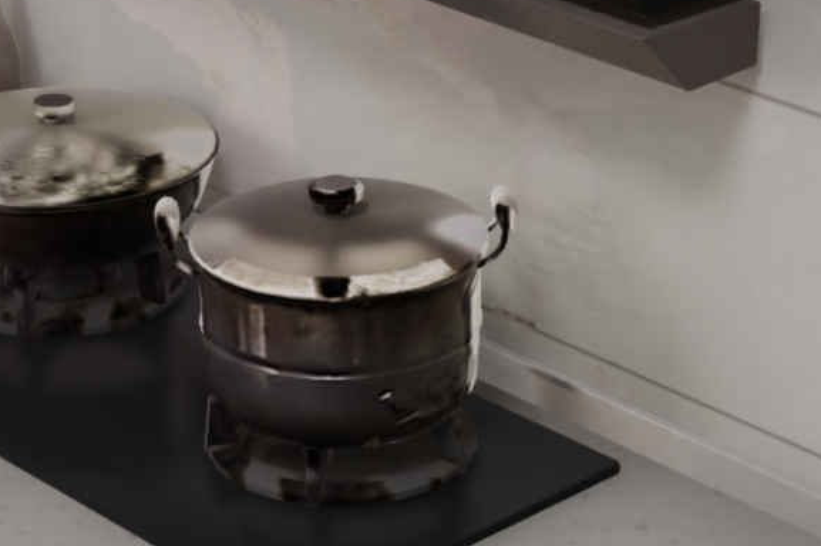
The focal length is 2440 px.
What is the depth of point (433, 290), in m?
2.06
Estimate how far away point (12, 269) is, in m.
2.46
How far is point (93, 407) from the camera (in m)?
2.27
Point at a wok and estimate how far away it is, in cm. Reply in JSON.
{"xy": [83, 152], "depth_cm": 235.8}
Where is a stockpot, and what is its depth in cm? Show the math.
Pixel: (350, 260)
Edge pixels: (336, 174), (336, 449)
Size in the image = 449 - 174 = 275 px
True size ≈ 23.6 cm
Depth = focal length * true size / size in the image = 2440 * 23.6 / 275 = 209.4 cm
